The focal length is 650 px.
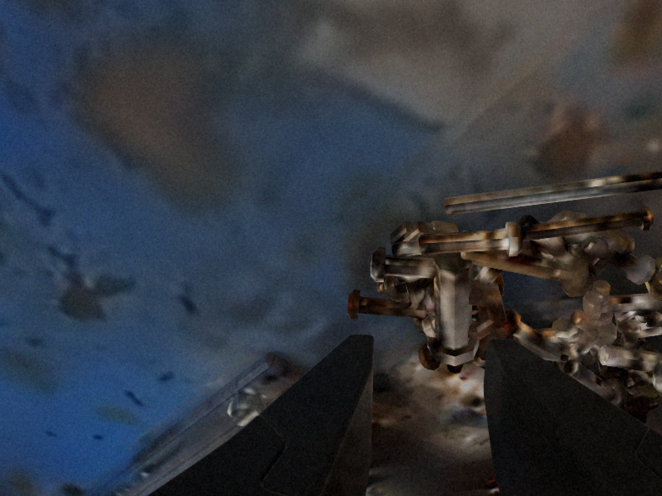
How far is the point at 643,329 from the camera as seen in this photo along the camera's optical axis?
4.74 inches

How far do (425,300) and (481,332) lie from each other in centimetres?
1.2

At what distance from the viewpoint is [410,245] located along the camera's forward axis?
0.11m

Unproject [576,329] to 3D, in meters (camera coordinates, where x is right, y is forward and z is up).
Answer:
(0.048, 0.123, -0.016)

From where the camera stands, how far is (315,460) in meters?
0.07

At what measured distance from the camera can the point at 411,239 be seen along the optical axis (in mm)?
112

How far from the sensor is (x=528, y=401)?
0.269 ft

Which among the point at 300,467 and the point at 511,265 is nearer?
the point at 300,467

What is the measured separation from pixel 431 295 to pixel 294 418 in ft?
0.17

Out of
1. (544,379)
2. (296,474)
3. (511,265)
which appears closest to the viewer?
(296,474)

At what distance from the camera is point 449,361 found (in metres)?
0.12

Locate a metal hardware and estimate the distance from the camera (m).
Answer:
[449, 346], 0.120 m

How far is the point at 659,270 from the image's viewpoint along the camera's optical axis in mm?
109

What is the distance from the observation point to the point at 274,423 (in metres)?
0.07

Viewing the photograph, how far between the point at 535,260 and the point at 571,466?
46mm

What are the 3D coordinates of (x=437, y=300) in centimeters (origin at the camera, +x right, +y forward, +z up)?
(1.9, 11.5, -0.9)

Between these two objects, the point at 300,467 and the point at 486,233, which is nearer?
the point at 300,467

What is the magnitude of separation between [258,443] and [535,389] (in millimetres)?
37
